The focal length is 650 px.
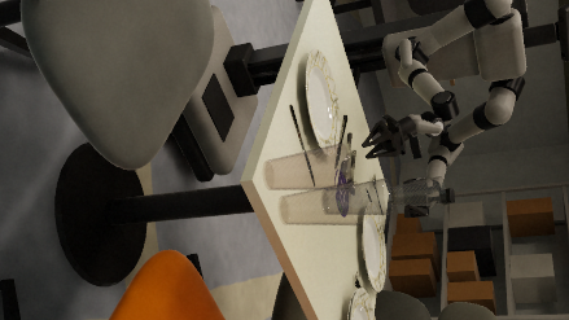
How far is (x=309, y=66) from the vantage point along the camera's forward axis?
1488 mm

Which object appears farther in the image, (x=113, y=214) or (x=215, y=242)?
(x=215, y=242)

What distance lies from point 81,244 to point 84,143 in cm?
30.4

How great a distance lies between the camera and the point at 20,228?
1.612 meters

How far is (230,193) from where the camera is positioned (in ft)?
5.757

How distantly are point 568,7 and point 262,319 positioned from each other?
1.775m

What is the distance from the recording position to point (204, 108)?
2225 mm

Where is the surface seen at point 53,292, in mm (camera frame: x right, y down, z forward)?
(-612, 351, 1695)

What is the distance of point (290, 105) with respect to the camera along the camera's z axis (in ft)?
4.551

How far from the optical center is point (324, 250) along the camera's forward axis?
4.911ft

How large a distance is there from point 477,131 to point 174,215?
1.040 m

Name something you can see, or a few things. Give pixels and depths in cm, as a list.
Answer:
- chair (128, 49): 127.5 cm
- clear drinking glass (296, 211): 124.0 cm

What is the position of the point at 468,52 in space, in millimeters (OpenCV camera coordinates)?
(561, -328, 2053)

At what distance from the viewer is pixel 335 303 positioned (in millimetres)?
1522

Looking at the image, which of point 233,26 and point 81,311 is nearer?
point 81,311

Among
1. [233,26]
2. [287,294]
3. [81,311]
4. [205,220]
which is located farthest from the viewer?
[233,26]

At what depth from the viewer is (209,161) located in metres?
2.349

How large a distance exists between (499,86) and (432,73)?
0.210 m
